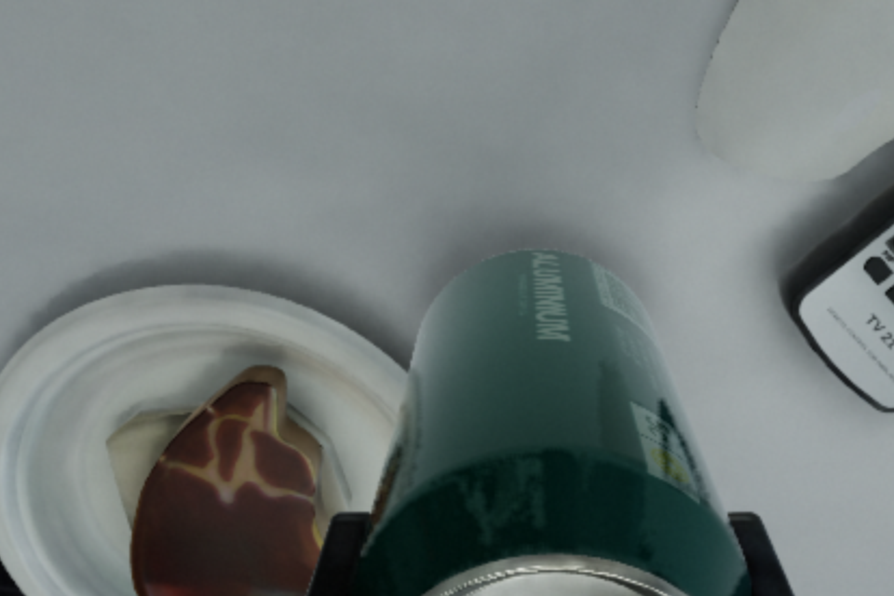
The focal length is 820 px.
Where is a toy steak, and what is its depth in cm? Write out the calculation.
Location: (234, 543)
Edges: (138, 499), (321, 481)
Size in the image = √((321 - 138)² + (499 - 481)²) = 184 px
Actual size ≈ 5.5 cm
Depth = focal length × actual size / size in the image = 820 × 5.5 / 184 = 24.5 cm
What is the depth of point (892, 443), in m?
0.257
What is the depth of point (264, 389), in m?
0.228
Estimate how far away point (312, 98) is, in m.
0.218
